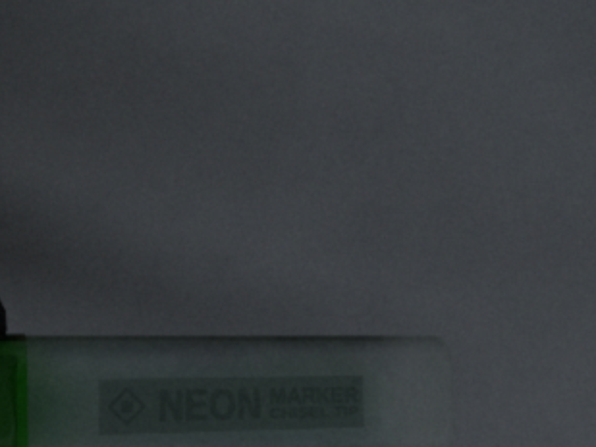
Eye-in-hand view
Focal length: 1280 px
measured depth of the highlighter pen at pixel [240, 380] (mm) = 215
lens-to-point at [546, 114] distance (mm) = 400
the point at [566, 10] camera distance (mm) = 407
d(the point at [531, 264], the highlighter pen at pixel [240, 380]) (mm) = 194
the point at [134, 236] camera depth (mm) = 350
